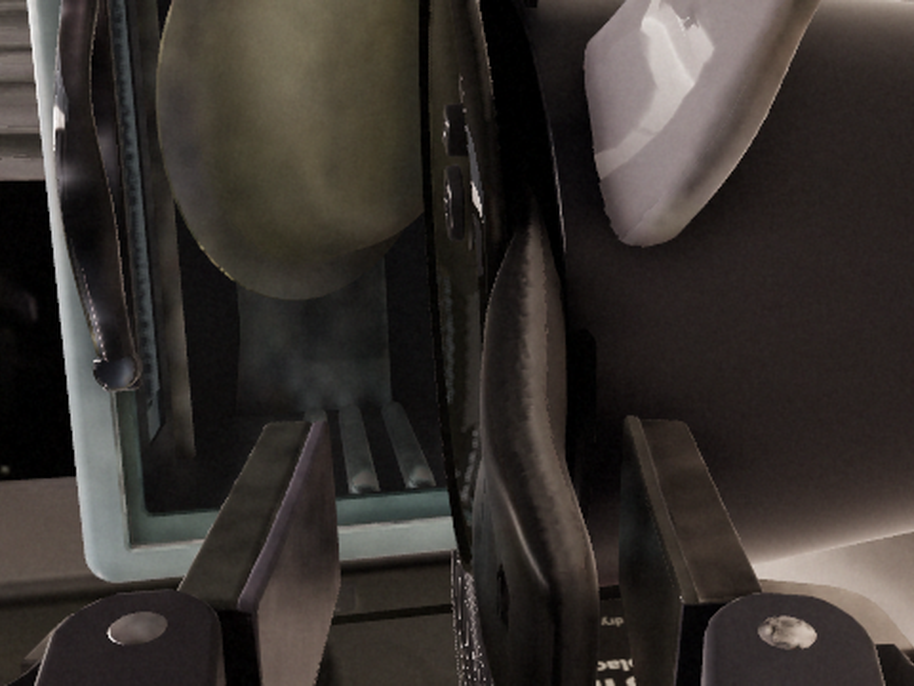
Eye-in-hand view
Centering the tool tip on the spot at (854, 212) calls for a sideways translation of 5.5cm to the right.
Straight-line range from the fingertips to the spot at (913, 441): 8.0cm.
Moving straight along its axis, the tool tip reaches the level of the spot at (854, 212) after 4.2cm.
